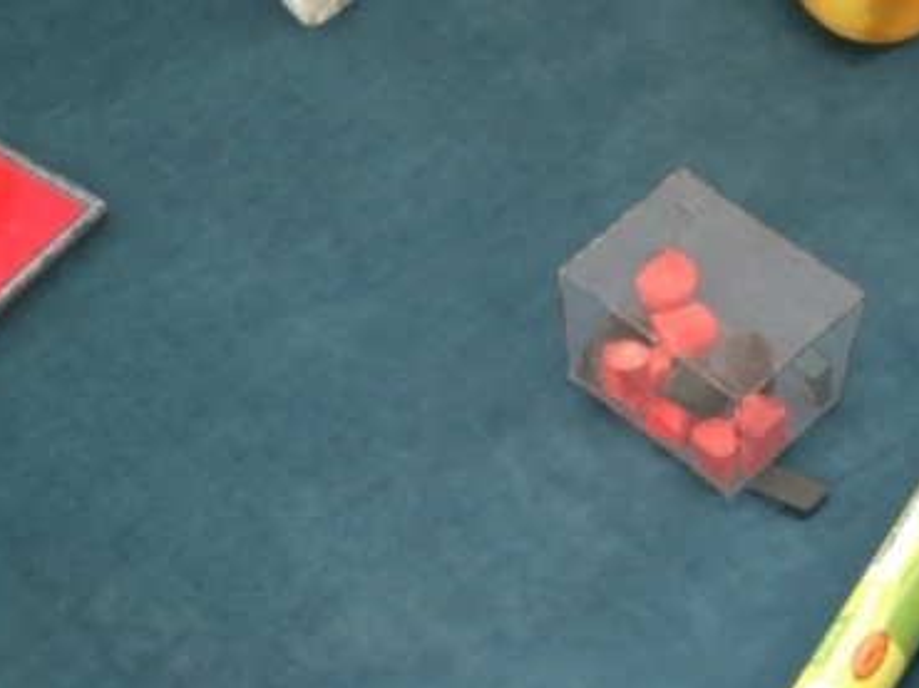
the clear box width across = 0.13 m
viewer distance to the clear box = 1.67 m
